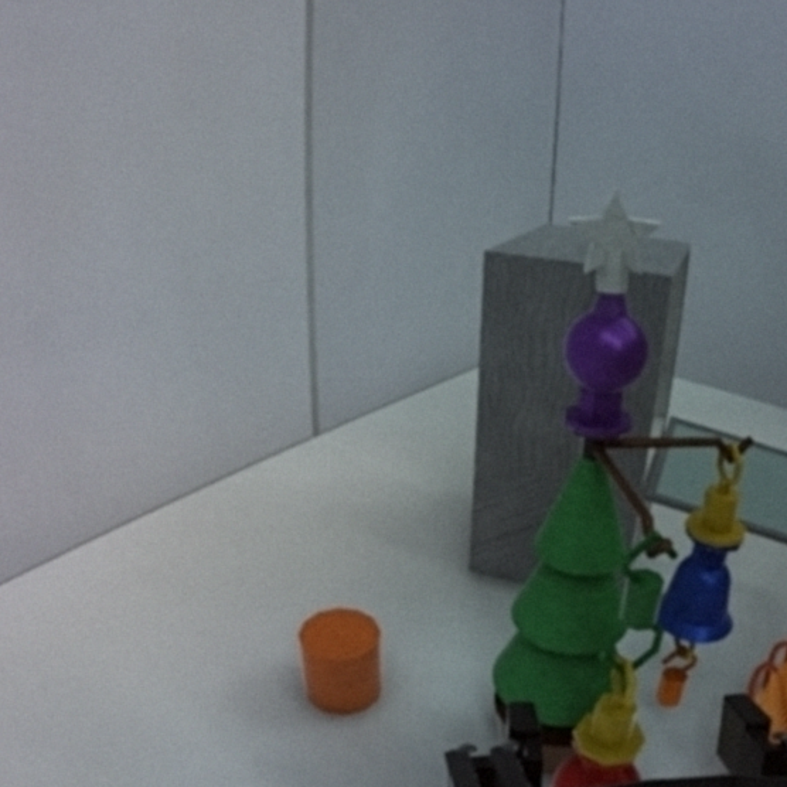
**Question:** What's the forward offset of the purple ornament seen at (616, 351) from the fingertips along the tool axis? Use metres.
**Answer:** 0.080

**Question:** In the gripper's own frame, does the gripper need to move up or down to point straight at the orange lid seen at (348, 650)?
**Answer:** down

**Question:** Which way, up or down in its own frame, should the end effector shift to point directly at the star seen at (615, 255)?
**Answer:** up

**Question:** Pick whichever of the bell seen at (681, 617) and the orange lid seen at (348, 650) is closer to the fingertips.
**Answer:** bell

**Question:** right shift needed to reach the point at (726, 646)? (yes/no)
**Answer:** Yes.

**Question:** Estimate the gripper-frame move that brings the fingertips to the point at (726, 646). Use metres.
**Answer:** right 0.119; down 0.059; forward 0.247

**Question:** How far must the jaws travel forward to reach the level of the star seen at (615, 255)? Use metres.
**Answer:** 0.076

